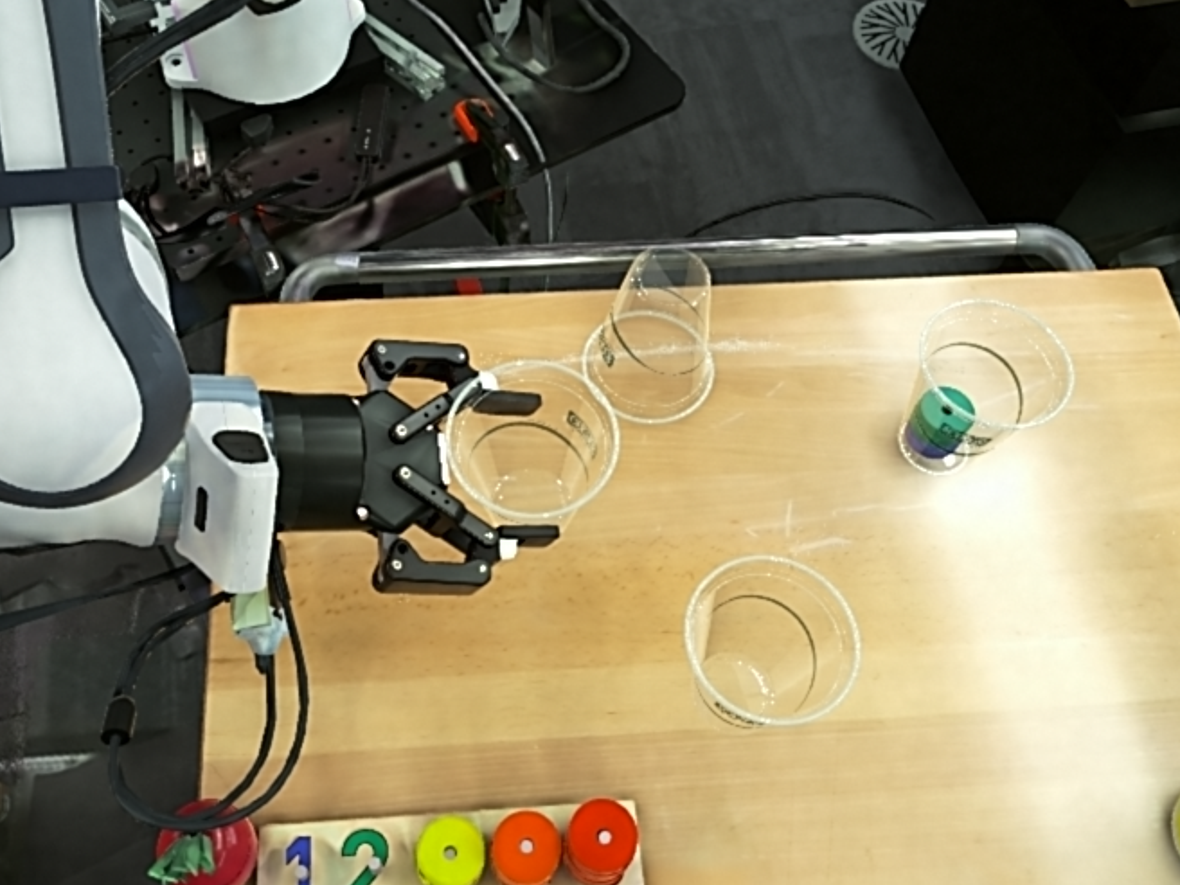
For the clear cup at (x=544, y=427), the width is 94 millimeters.
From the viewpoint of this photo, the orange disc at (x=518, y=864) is 602 millimeters away.
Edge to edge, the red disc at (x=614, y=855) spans 38 millimeters.
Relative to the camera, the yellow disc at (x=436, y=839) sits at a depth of 617 millimeters.
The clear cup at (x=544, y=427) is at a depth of 685 millimeters.
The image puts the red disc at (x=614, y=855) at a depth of 597 millimeters.
